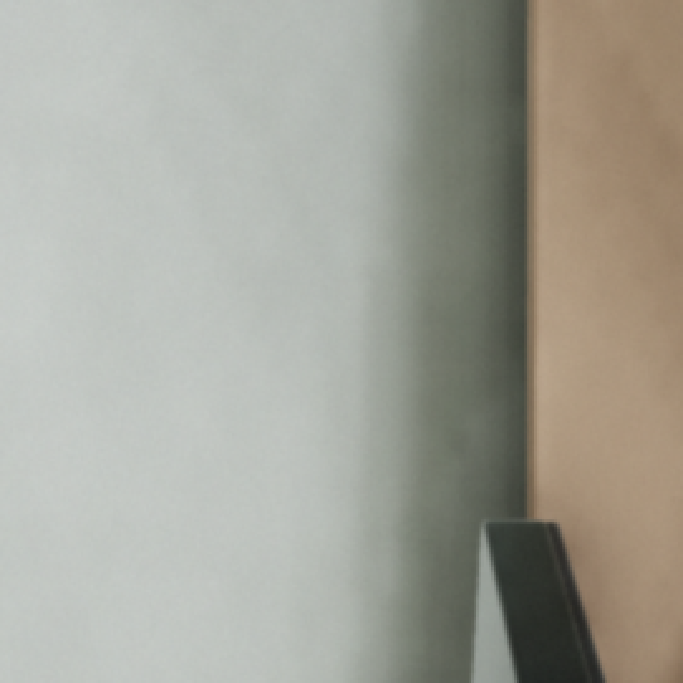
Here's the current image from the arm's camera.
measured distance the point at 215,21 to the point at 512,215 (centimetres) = 3.7
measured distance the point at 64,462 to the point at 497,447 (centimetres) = 4.4
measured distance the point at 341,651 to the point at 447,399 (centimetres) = 2.8
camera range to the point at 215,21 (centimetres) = 20.5
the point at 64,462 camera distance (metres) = 0.195
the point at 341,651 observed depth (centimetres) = 19.3
